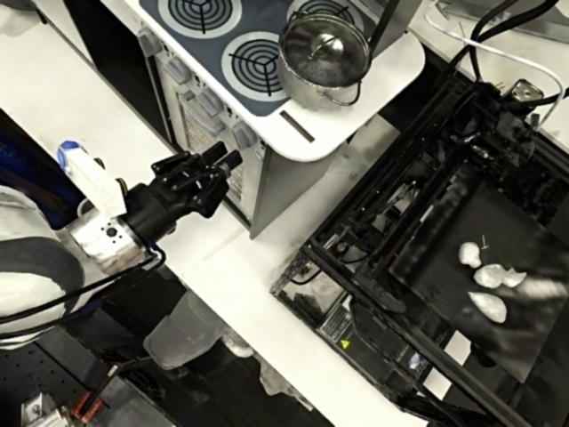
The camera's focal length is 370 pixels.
Prompt: How much distance separates the camera from the hob knob seen at 240,128?
Response: About 52.5 centimeters.

Prompt: Depth reading at the silver pot lid seen at 324,54?
Response: Around 47.3 centimeters.

Prompt: The spot at 94,318 — depth?
Response: Estimated at 165.9 centimeters.

Prompt: Kindly provide the distance between the hob knob seen at 240,128 and the silver pot lid seen at 324,54.
Response: Around 14.9 centimeters, point to point.

Prompt: The spot at 464,314 and the spot at 160,292: which one is nearer to the camera?
Response: The closer one is the spot at 464,314.

Prompt: Say the depth of the spot at 79,408.
Response: The spot at 79,408 sits about 60.9 centimeters away.

Prompt: Determine whether the spot at 327,127 is located at a distance greater than 22 centimeters from the camera. Reply YES or NO.
Response: YES

